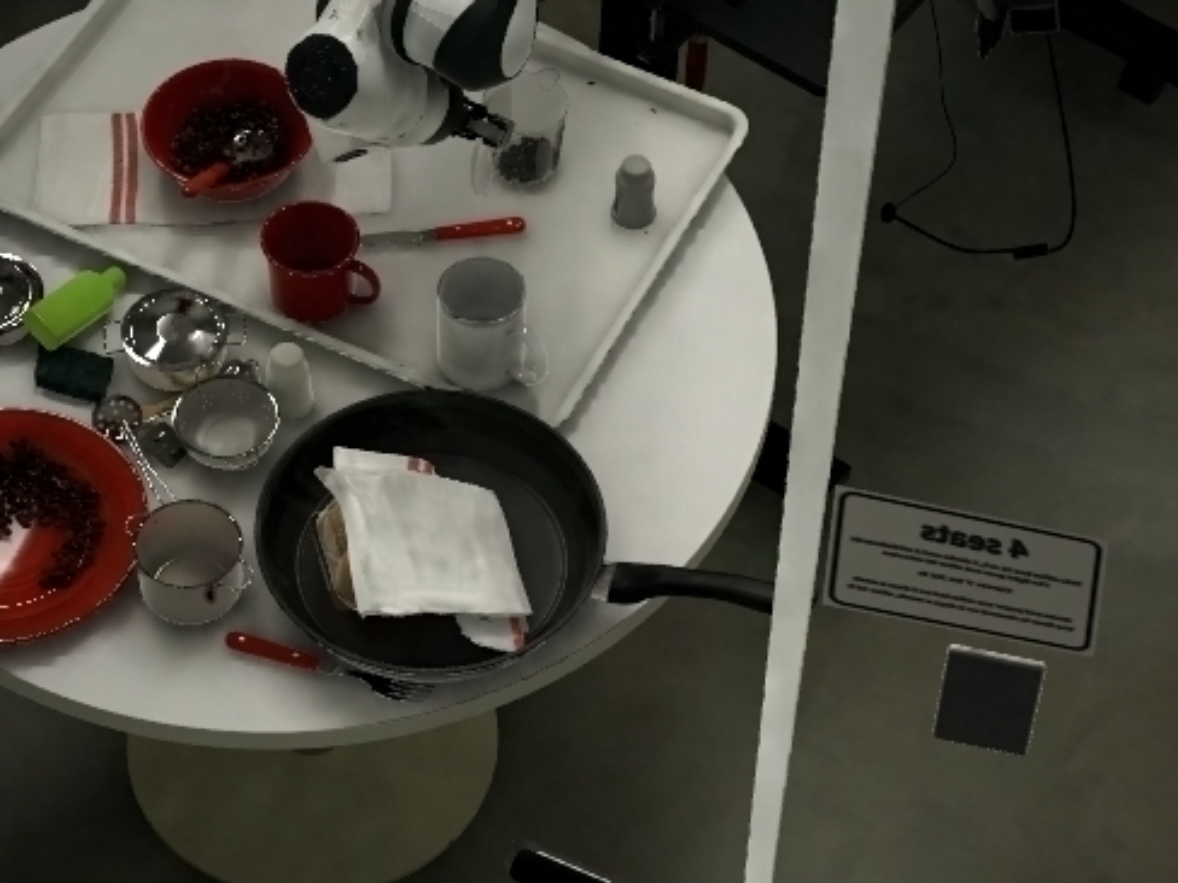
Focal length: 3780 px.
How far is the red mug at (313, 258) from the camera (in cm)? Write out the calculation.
True size ~ 11.2 cm
Opposite edges: (292, 202), (335, 316)
Size in the image = sqrt((335 - 292)**2 + (316 - 202)**2) = 122 px
Depth = focal length * true size / size in the image = 3780 * 11.2 / 122 = 347.0 cm
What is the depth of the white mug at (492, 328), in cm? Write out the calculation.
True size ~ 12.0 cm
Opposite edges: (492, 258), (492, 388)
Size in the image = 388 - 258 = 130 px
Depth = focal length * true size / size in the image = 3780 * 12.0 / 130 = 348.9 cm
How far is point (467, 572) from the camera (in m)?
3.292
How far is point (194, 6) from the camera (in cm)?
375.5
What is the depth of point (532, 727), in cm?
414.1
